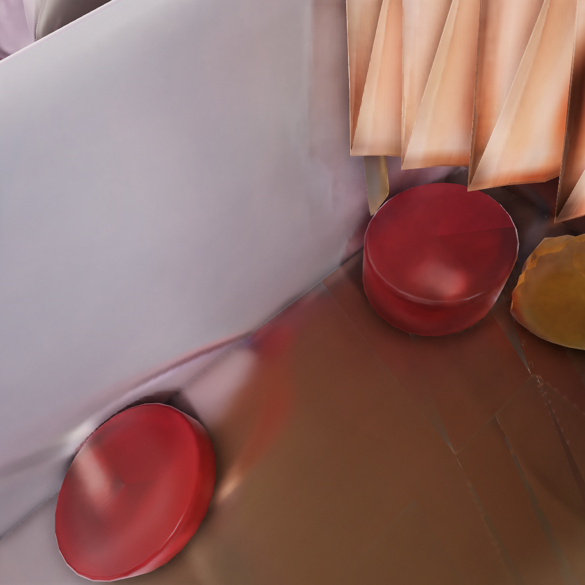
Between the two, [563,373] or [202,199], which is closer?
[202,199]

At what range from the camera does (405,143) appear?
0.065 meters

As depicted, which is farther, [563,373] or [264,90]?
[563,373]

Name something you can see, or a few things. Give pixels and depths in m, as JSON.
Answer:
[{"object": "short red cylinder", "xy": [159, 505], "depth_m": 0.096}]

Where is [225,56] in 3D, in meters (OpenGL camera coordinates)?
(-0.011, 0.040, -0.072)

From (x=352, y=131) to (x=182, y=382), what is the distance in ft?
0.278

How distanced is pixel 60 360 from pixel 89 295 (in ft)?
0.055

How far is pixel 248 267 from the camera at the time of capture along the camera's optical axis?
109mm

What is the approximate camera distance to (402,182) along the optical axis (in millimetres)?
127

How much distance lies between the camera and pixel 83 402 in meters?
0.101

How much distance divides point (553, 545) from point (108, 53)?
0.410 feet

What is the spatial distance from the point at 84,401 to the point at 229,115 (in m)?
0.074

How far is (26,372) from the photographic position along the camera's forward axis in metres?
0.085

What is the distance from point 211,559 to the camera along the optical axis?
101mm

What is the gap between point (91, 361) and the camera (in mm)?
95

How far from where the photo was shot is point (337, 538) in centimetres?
9.8

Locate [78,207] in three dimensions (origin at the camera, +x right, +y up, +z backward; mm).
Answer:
(-37, 15, -72)
